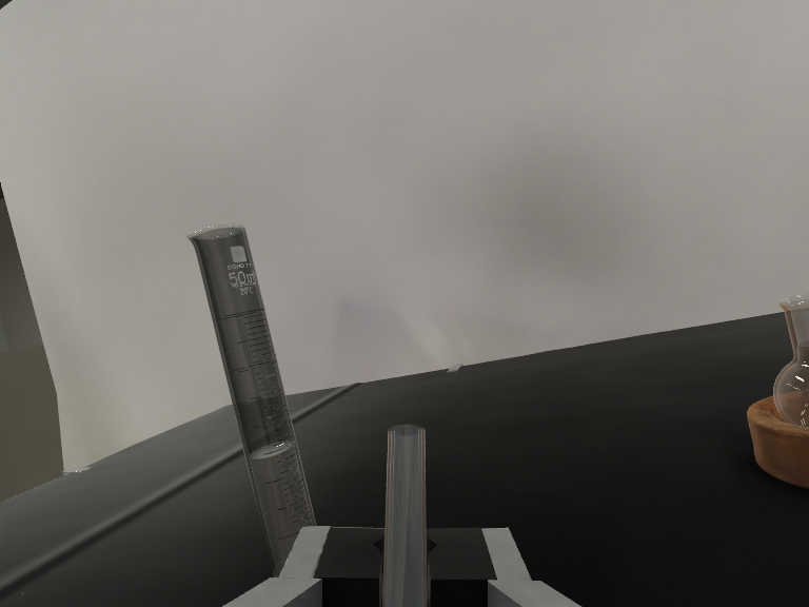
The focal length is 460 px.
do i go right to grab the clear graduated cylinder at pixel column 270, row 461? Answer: No.
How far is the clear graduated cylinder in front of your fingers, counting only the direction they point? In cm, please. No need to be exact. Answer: ~14 cm.
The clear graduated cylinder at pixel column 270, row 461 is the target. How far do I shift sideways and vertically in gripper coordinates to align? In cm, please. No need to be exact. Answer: Left by 7 cm and down by 3 cm.
